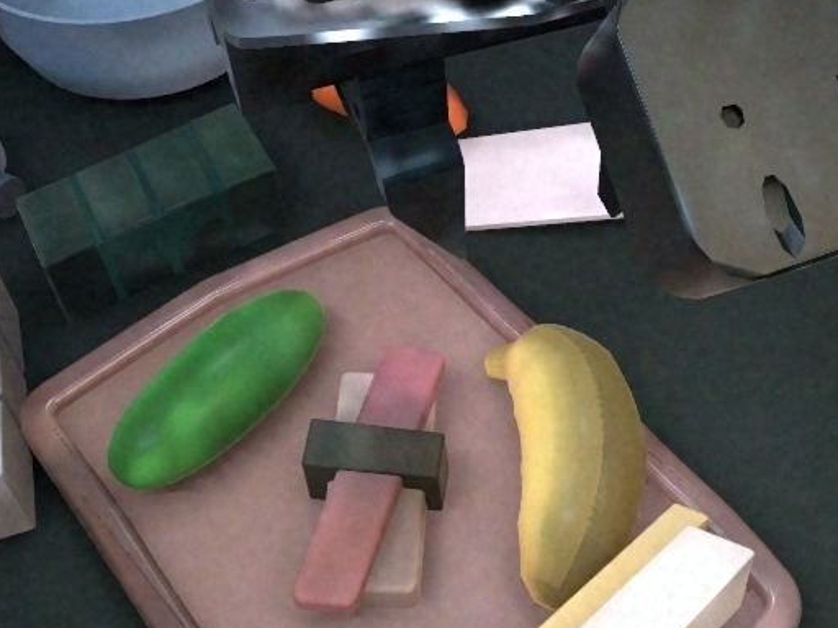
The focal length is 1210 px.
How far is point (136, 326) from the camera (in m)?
0.409
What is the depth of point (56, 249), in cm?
40.7
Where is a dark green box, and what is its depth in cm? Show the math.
Pixel: (228, 182)
Edge pixels: (41, 262), (269, 159)
Span in pixels = √((269 - 41)² + (262 - 159)²) = 250 px
Real span ≈ 8.5 cm
Distance = focal length · real span / span in pixels = 1210 · 8.5 / 250 = 41.1 cm
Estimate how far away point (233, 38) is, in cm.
22.9
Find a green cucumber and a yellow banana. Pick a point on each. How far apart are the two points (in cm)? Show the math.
Green cucumber: pixel (200, 424), depth ≈ 36.3 cm
Yellow banana: pixel (562, 378), depth ≈ 36.3 cm
Difference across the image ≈ 10.9 cm
Depth difference = 36.3 - 36.3 = 0.0 cm
Total distance = √(difference across the image² + depth difference²) = √(10.9² + 0.0²) = 10.9 cm
